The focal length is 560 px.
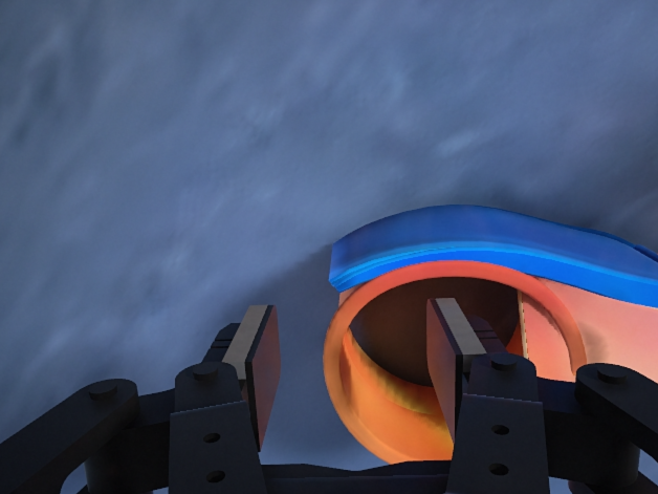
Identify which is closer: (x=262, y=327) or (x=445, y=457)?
(x=262, y=327)

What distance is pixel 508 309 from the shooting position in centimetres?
21.6

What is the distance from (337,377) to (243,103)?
0.337ft

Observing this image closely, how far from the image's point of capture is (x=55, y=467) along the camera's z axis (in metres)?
0.09

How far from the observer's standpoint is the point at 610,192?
0.673ft

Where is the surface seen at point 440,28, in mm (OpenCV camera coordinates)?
(39, -75, 192)

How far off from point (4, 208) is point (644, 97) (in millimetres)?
240

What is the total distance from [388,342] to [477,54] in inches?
4.42

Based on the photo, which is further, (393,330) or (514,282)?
(393,330)

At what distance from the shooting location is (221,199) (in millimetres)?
210

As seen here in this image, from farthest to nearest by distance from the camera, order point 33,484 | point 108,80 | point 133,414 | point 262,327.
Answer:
point 108,80 > point 262,327 > point 133,414 > point 33,484

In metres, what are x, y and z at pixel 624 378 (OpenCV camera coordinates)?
(0.053, 0.023, 0.099)

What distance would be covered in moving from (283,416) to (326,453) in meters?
0.02

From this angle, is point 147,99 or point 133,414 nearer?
point 133,414

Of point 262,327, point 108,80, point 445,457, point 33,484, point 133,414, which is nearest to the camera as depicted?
point 33,484

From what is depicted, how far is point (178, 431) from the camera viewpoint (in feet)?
0.27

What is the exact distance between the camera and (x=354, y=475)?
0.269 feet

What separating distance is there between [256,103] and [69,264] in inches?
3.83

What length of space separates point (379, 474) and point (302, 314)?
0.14 meters

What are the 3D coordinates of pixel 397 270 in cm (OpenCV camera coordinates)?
(1.9, 0.6, 15.3)

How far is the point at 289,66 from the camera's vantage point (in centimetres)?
19.7

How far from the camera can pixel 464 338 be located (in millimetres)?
123

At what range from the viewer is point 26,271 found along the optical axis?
0.719ft
